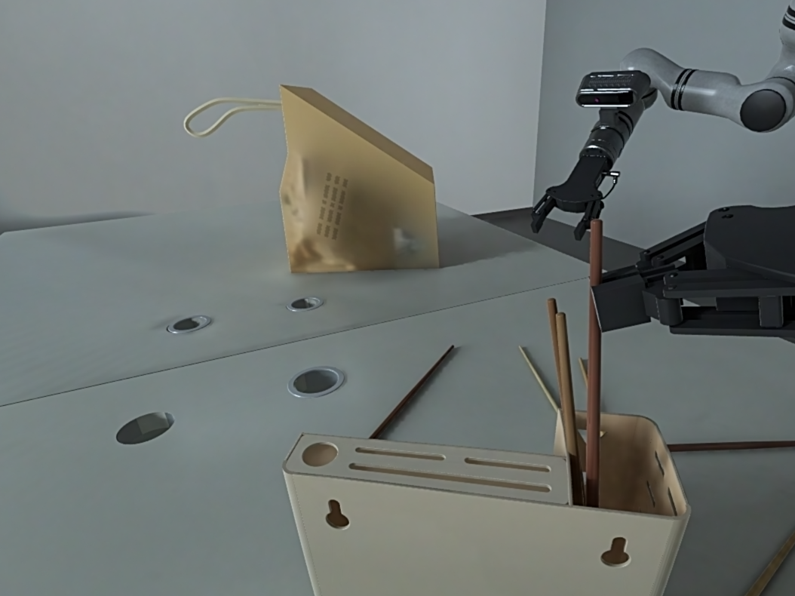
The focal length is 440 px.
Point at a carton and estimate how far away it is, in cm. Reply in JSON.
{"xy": [337, 183], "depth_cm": 90.1}
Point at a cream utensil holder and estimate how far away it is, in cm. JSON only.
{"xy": [388, 549], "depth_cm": 24.7}
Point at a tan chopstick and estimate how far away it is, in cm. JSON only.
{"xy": [567, 381], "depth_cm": 22.0}
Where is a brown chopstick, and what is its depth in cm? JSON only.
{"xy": [595, 354], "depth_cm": 19.6}
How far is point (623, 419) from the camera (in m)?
0.27
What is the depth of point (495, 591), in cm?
24.8
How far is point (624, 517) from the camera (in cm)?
20.6
